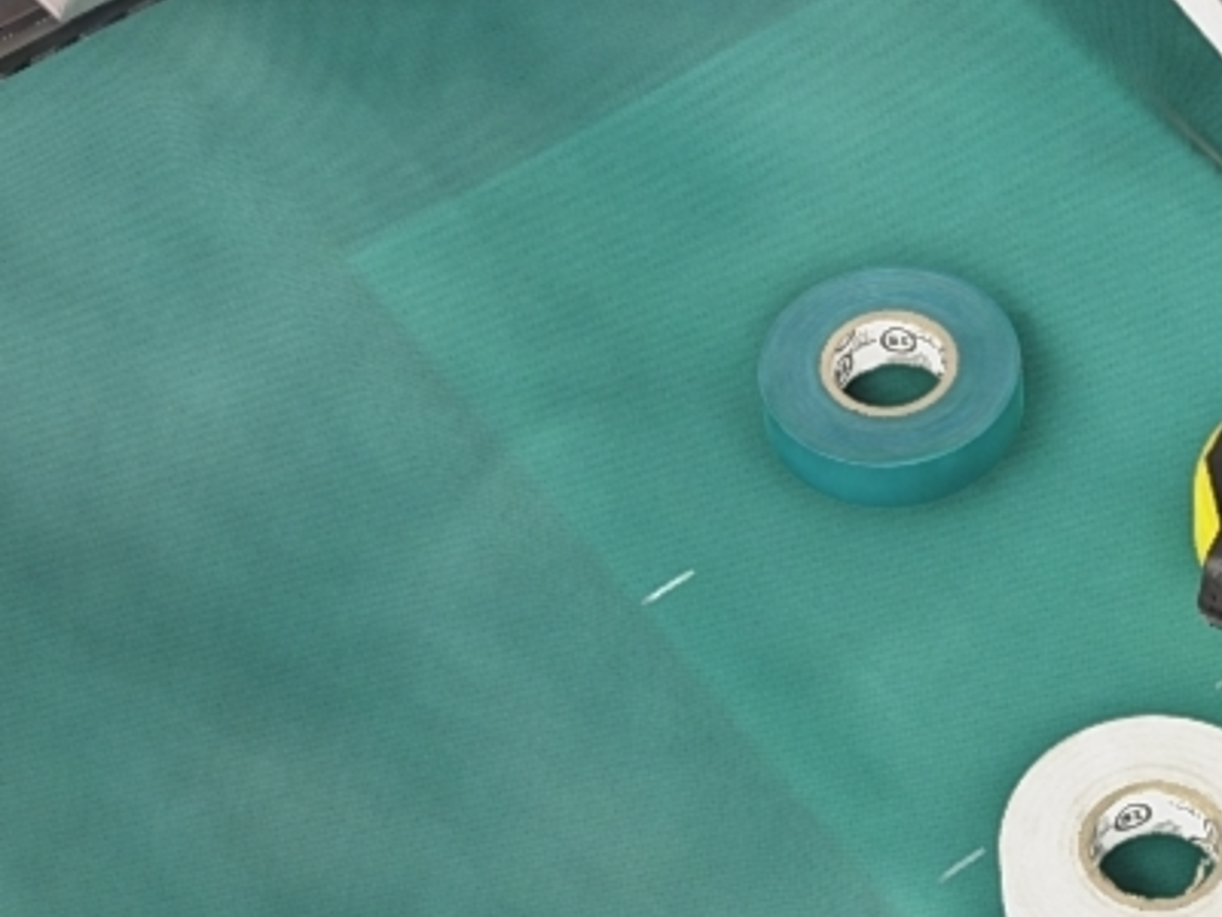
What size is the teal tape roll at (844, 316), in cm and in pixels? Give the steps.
True size ≈ 7.2 cm
Opposite edges: (761, 386), (1023, 386)
Apparent size = 1023 − 761 = 262 px
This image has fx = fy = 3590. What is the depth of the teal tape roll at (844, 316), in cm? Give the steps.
Depth = focal length × true size / apparent size = 3590 × 7.2 / 262 = 98.7 cm
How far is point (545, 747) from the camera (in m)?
0.96
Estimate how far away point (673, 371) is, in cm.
102.0
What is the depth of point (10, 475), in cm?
104.1
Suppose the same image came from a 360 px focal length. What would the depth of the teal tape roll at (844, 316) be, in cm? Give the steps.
Depth = focal length × true size / apparent size = 360 × 7.2 / 262 = 9.9 cm
